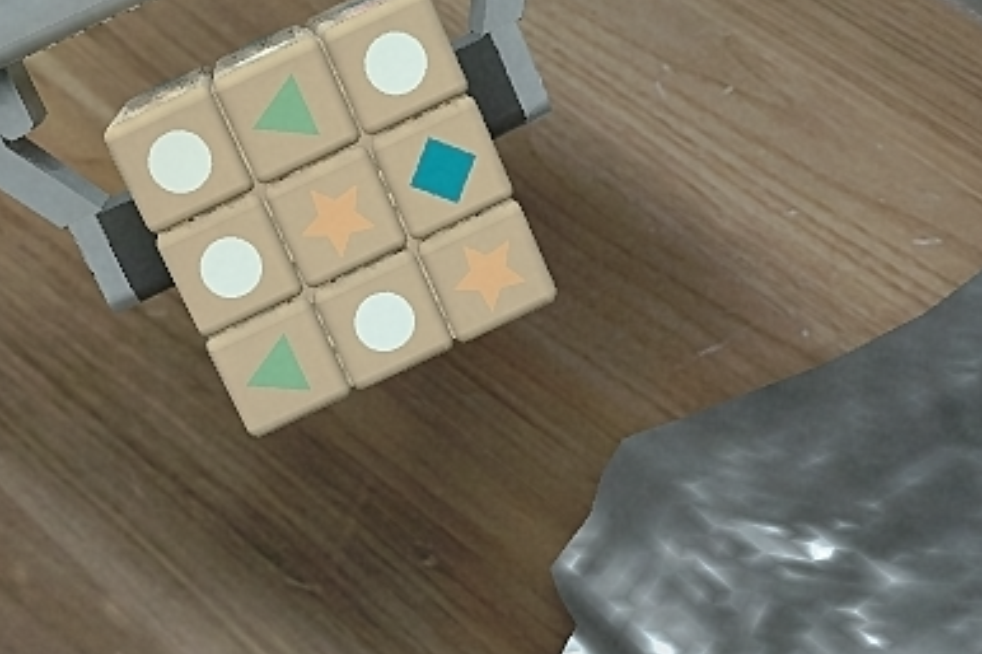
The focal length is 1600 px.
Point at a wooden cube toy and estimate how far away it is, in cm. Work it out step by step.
Location: (372, 194)
Edge pixels: (255, 43), (405, 368)
Apparent size = √((405 - 255)² + (368 - 43)²) = 358 px
Actual size ≈ 6.1 cm
Distance from the camera = focal length · actual size / apparent size = 1600 · 6.1 / 358 = 27.3 cm
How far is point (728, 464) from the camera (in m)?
0.441
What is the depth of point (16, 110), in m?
0.267
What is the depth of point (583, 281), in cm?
49.2
